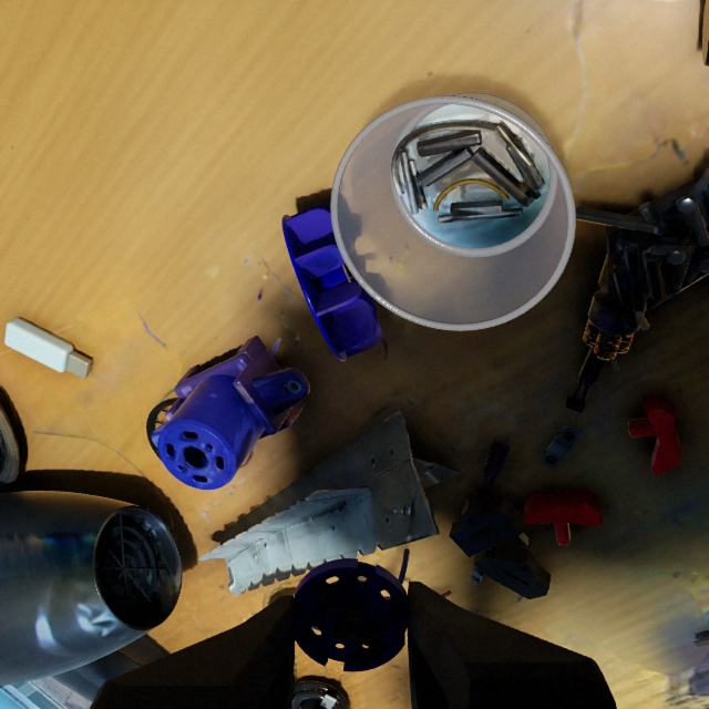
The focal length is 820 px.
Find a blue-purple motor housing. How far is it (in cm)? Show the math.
Location: (223, 404)
Edge pixels: (165, 466), (276, 364)
Apparent size = √((276 − 165)² + (466 − 364)²) = 151 px
Real size ≈ 5.3 cm
Distance = focal length × real size / apparent size = 820 × 5.3 / 151 = 28.8 cm
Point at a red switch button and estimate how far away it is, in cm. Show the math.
Location: (665, 417)
Edge pixels: (647, 395), (662, 474)
Apparent size = √((662 − 647)² + (474 − 395)²) = 80 px
Real size ≈ 2.7 cm
Distance = focal length × real size / apparent size = 820 × 2.7 / 80 = 27.7 cm
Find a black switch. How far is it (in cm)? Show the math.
Location: (522, 579)
Edge pixels: (473, 563), (549, 582)
Apparent size = √((549 − 473)² + (582 − 563)²) = 78 px
Real size ≈ 2.9 cm
Distance = focal length × real size / apparent size = 820 × 2.9 / 78 = 30.5 cm
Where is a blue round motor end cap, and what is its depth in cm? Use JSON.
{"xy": [374, 617], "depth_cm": 18.4}
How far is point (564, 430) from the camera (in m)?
0.276
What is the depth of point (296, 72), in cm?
24.3
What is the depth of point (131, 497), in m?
0.364
